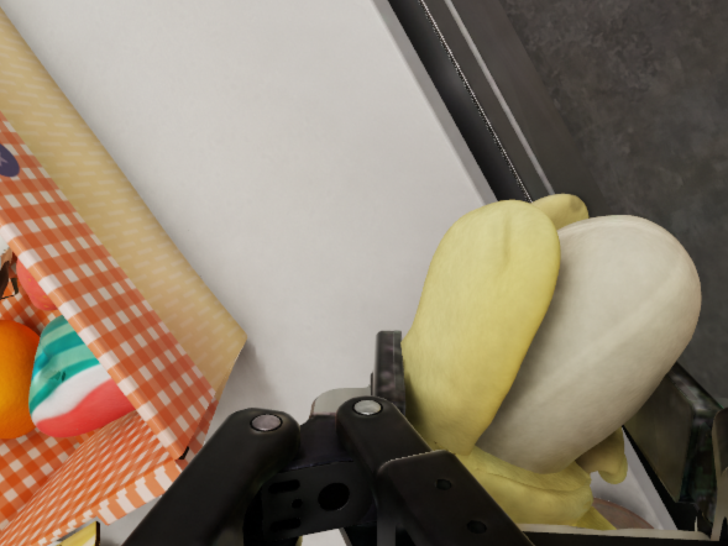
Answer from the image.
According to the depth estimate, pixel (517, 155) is 0.33 meters from the camera.
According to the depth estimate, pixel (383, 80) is 0.25 meters from the camera.
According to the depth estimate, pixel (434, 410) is 0.13 meters from the camera.
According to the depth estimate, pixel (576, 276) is 0.13 meters from the camera.
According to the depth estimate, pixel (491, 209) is 0.13 meters from the camera.
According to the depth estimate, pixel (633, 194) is 1.06 meters from the camera.
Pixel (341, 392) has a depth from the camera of 0.14 meters.
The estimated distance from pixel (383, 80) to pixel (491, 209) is 0.14 meters.
